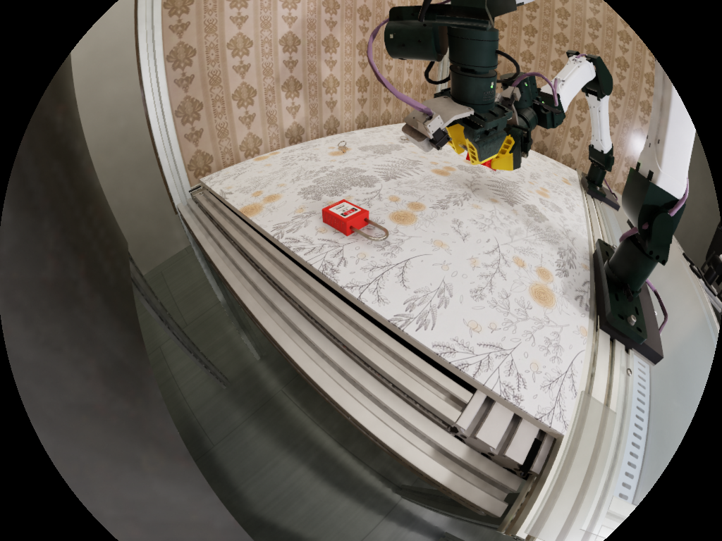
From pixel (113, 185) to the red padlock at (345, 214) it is 158 cm.
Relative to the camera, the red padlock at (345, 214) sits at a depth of 29 cm.
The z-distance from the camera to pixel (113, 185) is 88 cm.
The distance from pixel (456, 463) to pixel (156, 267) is 192 cm.
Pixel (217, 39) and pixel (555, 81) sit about 73 cm from each other.
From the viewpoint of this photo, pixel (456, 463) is 15 cm away.
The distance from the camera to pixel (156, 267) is 134 cm.
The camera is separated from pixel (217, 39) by 32 cm.
